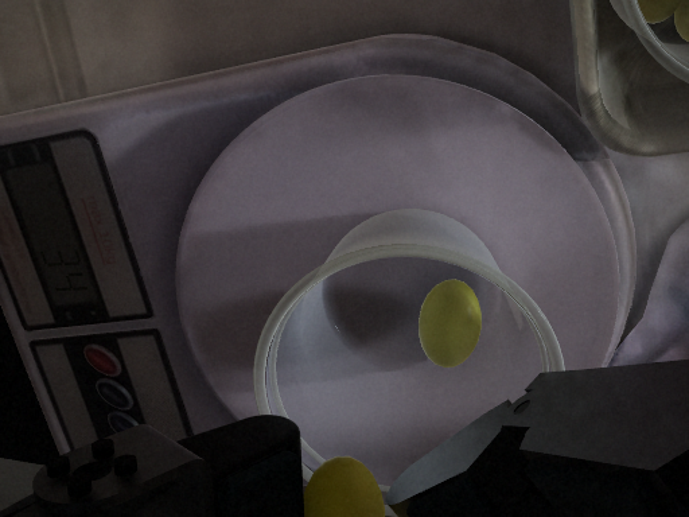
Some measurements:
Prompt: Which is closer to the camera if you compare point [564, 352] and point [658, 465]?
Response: Point [658, 465]

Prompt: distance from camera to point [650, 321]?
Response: 26.6 centimeters

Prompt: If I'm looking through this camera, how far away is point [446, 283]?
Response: 21.6 centimeters

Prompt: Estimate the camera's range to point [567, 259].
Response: 22.3 centimeters

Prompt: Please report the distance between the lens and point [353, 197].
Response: 22.3 centimeters

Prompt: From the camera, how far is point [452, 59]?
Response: 22.2 centimeters

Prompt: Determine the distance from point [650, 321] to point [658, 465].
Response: 19.3 centimeters

